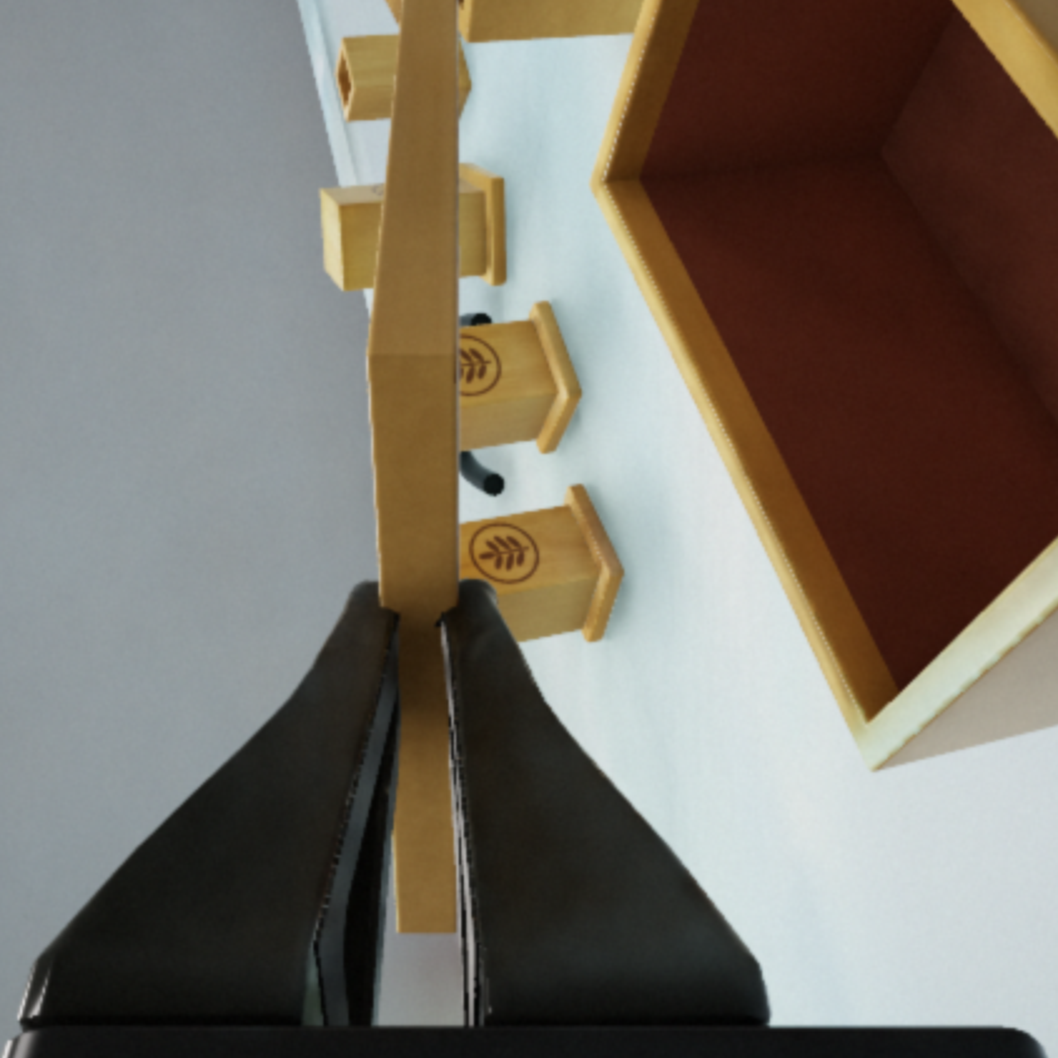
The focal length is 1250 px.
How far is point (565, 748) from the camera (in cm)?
11.3
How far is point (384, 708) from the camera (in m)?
0.129
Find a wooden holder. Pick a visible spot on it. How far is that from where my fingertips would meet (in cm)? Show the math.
Where the fingertips would meet: at (425, 613), depth ≈ 15.8 cm
Wooden holder: at (495, 199), depth ≈ 61.8 cm
Forward = object depth - fingertip depth = 61.8 - 15.8 = 46.0 cm
Right of the fingertips ≈ 2.1 cm
Down from the fingertips ≈ -15.9 cm
Straight-line distance = √(forward² + right² + down²) = √(46.0² + 2.1² + (-15.9)²) = 48.7 cm
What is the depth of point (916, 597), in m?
0.251
